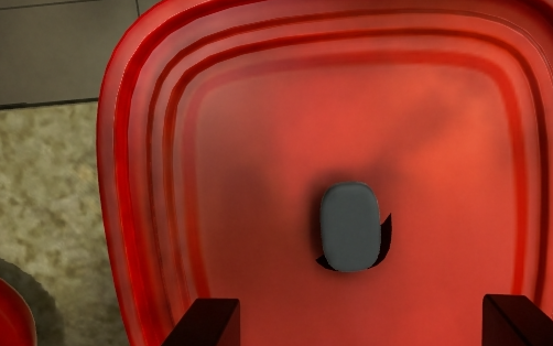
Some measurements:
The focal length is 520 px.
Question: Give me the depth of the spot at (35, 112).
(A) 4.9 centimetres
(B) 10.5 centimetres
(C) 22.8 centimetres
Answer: C

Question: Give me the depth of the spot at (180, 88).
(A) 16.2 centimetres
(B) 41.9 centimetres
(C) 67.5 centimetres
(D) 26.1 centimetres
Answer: A

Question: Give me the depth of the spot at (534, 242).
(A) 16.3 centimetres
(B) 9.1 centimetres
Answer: A

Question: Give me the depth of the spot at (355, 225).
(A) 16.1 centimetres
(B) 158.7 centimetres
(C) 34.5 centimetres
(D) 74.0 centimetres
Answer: A

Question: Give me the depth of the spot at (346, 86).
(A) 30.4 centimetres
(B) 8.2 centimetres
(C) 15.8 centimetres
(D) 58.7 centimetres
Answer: C

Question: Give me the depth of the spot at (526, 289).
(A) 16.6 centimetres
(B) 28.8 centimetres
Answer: A

